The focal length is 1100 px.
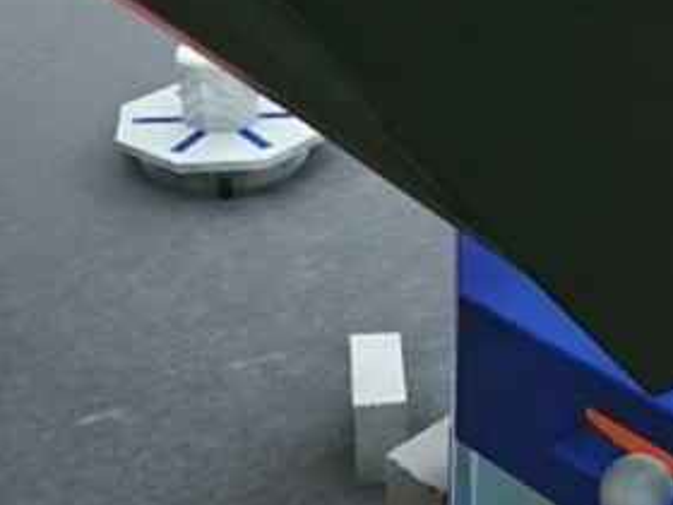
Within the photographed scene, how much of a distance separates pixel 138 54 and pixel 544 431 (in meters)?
0.468

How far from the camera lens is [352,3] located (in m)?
0.048

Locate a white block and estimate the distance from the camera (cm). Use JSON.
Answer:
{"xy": [378, 388], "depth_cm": 27.1}

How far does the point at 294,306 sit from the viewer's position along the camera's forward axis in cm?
35.1

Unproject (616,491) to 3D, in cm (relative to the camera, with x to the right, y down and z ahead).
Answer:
(2.4, 2.1, 9.3)

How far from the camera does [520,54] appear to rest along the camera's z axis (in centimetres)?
4.8

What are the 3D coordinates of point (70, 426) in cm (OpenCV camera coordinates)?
(-7.0, 4.7, 30.5)

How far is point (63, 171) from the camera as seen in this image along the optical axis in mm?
436

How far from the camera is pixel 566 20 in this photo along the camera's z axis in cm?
4.7

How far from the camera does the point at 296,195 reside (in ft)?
1.362

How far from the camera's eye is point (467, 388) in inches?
4.17

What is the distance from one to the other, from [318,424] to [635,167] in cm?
25.6

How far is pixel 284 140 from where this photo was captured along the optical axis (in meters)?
0.419
